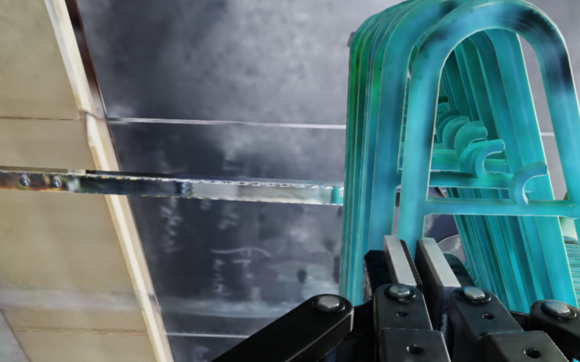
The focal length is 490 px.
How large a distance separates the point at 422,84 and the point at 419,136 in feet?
0.049

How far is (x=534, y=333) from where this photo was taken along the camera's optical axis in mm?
94

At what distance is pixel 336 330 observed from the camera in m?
0.107

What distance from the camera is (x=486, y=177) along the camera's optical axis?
0.172m

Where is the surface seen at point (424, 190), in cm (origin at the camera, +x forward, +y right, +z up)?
(15.1, 4.2, -0.3)

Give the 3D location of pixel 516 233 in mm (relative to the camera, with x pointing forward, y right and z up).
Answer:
(216, 103, -24)

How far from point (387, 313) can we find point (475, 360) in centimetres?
2.1

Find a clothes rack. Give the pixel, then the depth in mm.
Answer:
(175, 185), 632 mm

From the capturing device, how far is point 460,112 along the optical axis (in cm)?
23.6

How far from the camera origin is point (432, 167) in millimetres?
194

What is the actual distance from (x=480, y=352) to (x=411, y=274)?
3.7 centimetres

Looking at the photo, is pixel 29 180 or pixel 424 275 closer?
pixel 424 275

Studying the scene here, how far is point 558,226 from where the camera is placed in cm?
17.4

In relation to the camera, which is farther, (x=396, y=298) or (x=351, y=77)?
(x=351, y=77)

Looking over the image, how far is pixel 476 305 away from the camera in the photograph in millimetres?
114

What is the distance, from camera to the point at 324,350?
105 mm

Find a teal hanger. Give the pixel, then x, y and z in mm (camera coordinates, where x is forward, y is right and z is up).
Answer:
(416, 127), at (145, 38, 16)

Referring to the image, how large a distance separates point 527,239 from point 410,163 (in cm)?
8.7

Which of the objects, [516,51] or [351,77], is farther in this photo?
[351,77]
